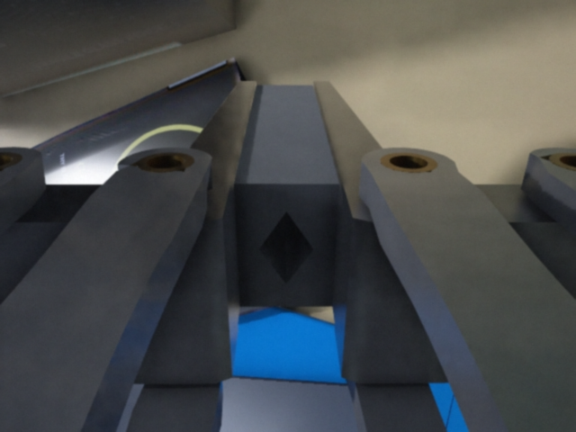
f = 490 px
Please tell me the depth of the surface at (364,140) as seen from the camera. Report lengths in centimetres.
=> I'd say 7.5cm.
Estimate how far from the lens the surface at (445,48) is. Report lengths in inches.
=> It's 5.9in away.
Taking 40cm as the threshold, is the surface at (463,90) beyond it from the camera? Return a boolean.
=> False
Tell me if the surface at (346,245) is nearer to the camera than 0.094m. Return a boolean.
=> True
